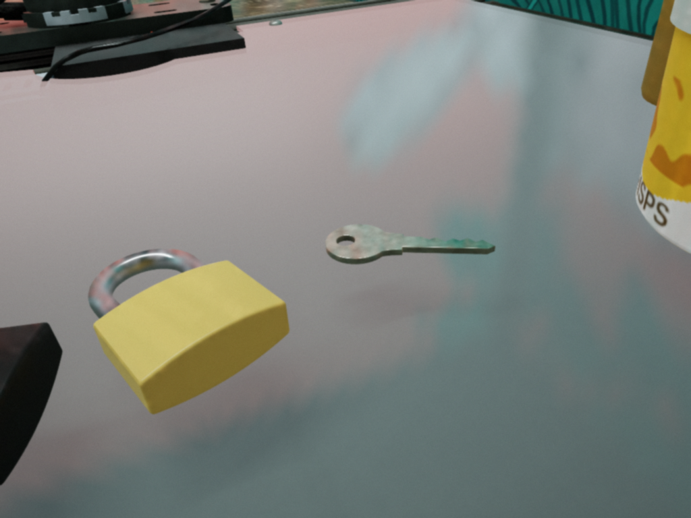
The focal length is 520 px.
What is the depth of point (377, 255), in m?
0.127
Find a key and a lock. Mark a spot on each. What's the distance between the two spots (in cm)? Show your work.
Key: pixel (366, 239), depth ≈ 13.3 cm
Lock: pixel (220, 301), depth ≈ 10.0 cm
Offset across the image ≈ 3.2 cm
Depth offset = 13.3 - 10.0 = 3.3 cm
Distance = √(offset across the image² + depth offset²) = √(3.2² + 3.3²) = 4.6 cm
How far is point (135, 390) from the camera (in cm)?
9.1
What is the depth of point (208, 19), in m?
0.363
